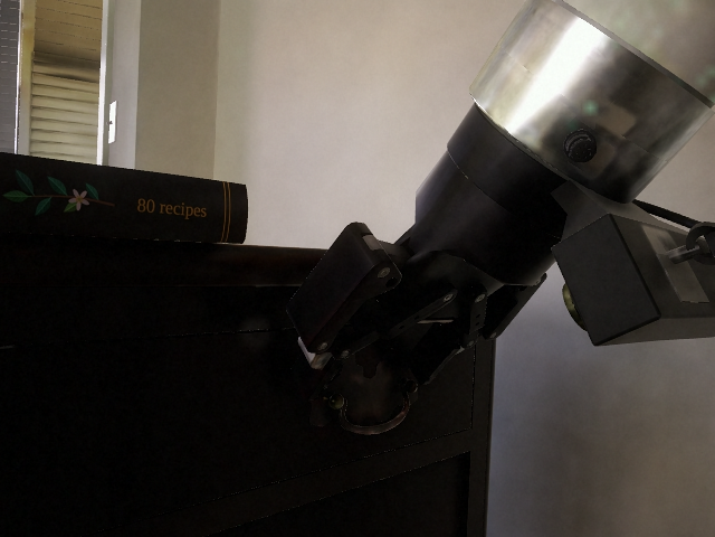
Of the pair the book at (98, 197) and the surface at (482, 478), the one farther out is the surface at (482, 478).
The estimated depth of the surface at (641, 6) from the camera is 182 millimetres.
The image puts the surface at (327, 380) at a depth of 285 millimetres.
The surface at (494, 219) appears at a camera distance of 229 millimetres.
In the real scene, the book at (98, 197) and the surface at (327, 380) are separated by 144 millimetres, point to point.
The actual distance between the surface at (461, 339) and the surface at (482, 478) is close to 163 millimetres.
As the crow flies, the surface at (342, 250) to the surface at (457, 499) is 271 millimetres.
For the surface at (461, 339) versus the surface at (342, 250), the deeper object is the surface at (461, 339).
